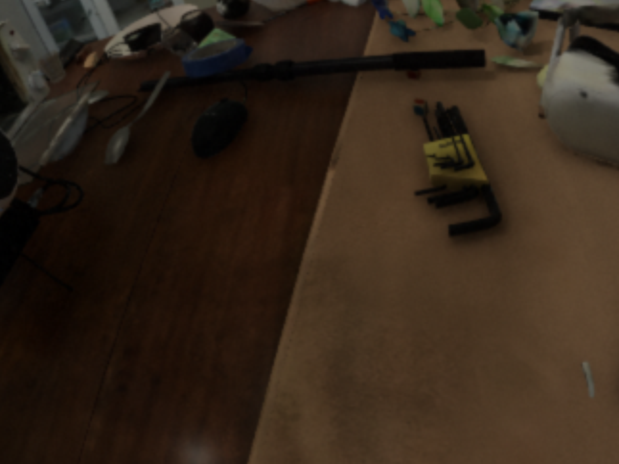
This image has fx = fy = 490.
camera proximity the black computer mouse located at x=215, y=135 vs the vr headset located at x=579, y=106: the vr headset
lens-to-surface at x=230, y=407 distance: 377 mm
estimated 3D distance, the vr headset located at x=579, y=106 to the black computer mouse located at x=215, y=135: 421 mm
